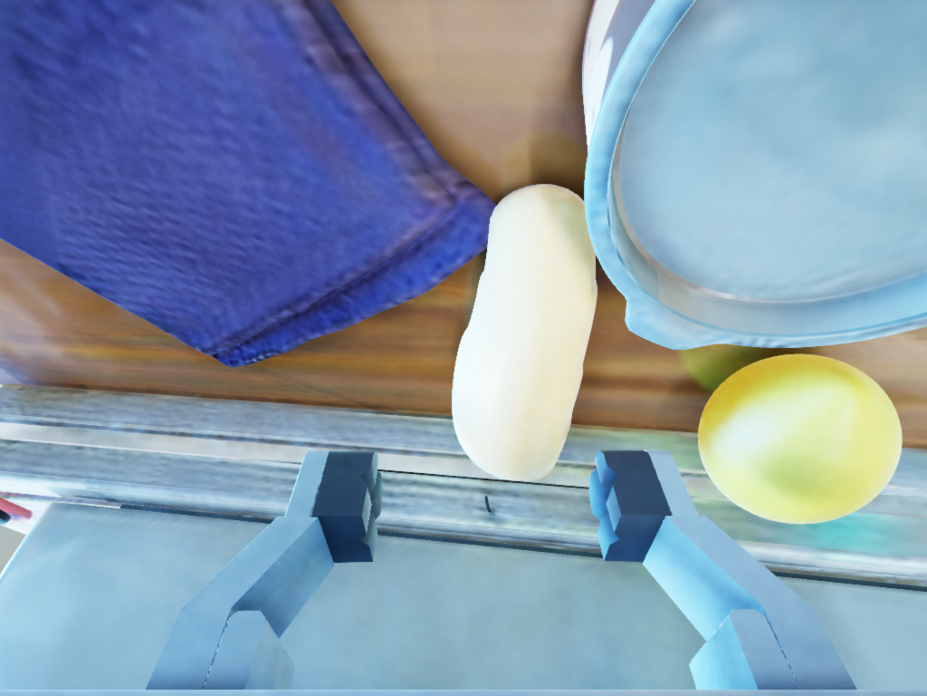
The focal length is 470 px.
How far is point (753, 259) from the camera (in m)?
0.07
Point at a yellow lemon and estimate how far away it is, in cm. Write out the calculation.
Pixel: (782, 436)
Edges: (799, 354), (799, 523)
Size in the image = 523 - 354 = 169 px
Real size ≈ 4.0 cm
Distance = focal length · real size / size in the image = 470 · 4.0 / 169 = 11.1 cm
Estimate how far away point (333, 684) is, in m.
0.13
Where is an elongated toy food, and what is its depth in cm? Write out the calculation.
Pixel: (492, 381)
Edges: (470, 317), (587, 346)
Size in the image = √((587 - 470)² + (346 - 317)²) = 121 px
Real size ≈ 2.6 cm
Distance = focal length · real size / size in the image = 470 · 2.6 / 121 = 10.1 cm
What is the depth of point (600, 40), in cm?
6.1
